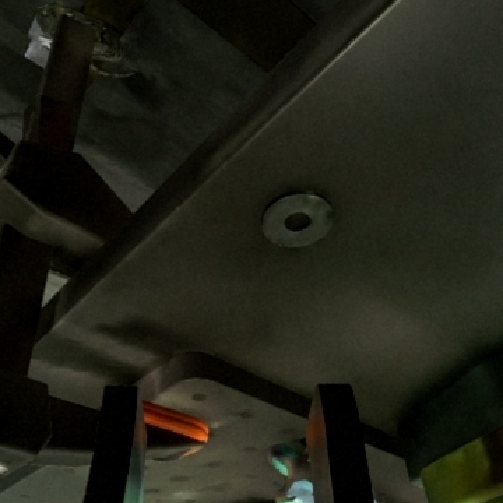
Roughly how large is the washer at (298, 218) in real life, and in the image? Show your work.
True size ≈ 2.0 cm
Edges: (261, 218), (333, 218)
Apparent size = 333 - 261 = 72 px
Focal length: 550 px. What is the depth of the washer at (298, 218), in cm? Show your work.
Depth = focal length · true size / apparent size = 550 · 2.0 / 72 = 15.3 cm
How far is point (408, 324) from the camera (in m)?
0.193
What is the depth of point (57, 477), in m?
0.278
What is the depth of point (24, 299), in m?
0.204
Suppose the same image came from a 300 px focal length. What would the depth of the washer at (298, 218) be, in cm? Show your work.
Depth = focal length · true size / apparent size = 300 · 2.0 / 72 = 8.3 cm
